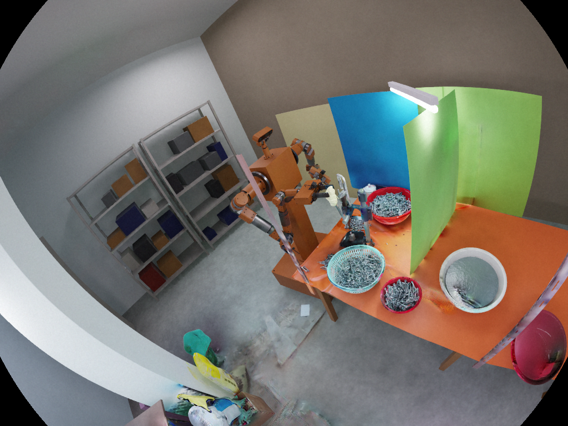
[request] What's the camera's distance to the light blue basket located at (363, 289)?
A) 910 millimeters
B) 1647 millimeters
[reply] A) 910 millimeters
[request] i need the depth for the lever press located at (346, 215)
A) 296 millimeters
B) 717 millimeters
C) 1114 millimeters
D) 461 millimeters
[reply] C) 1114 millimeters
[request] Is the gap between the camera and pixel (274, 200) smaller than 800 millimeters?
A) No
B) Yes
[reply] A) No
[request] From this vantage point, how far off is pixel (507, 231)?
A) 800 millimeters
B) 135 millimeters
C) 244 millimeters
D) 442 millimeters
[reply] A) 800 millimeters
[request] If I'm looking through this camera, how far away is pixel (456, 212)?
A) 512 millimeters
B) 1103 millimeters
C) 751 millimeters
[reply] B) 1103 millimeters
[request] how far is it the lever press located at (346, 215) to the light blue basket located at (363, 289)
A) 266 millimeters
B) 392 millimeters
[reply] B) 392 millimeters
